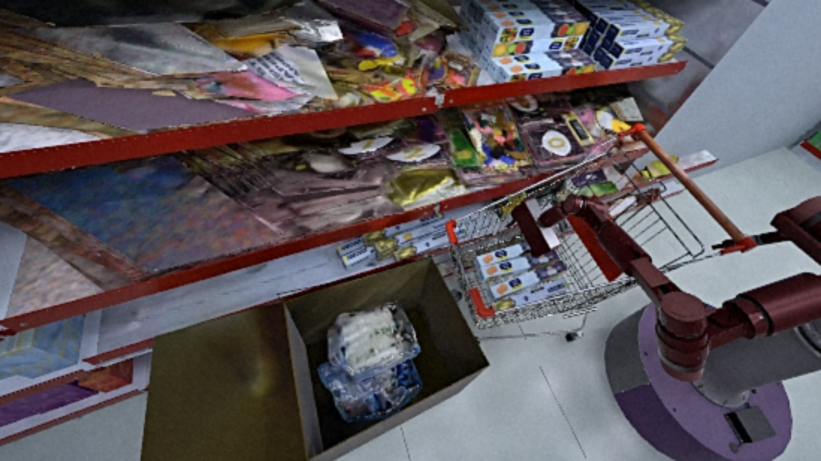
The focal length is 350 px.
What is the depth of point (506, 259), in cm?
131.2
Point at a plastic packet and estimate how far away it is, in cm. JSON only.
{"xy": [383, 201], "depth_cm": 100.1}
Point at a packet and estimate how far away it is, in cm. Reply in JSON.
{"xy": [141, 208], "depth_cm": 83.3}
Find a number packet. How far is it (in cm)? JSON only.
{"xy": [552, 145], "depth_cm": 123.2}
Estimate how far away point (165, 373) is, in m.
0.894
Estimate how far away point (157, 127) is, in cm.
63.3
